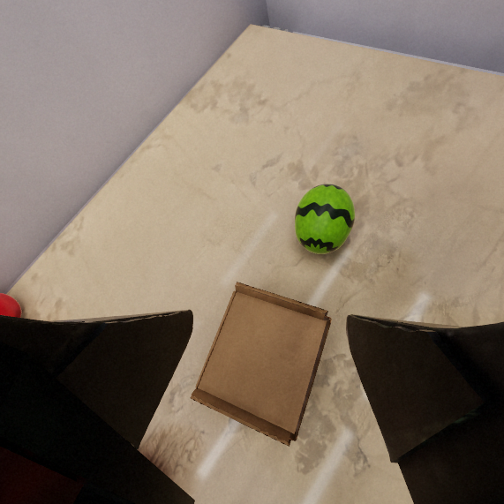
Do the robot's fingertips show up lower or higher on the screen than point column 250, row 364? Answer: higher
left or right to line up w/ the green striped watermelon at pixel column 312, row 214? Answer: right
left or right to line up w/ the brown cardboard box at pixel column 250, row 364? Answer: left
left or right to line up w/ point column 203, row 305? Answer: left
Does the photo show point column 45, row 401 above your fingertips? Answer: no
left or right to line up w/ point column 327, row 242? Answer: right
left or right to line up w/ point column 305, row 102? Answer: right
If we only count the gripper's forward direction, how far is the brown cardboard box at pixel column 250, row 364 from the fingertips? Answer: about 3.1 cm
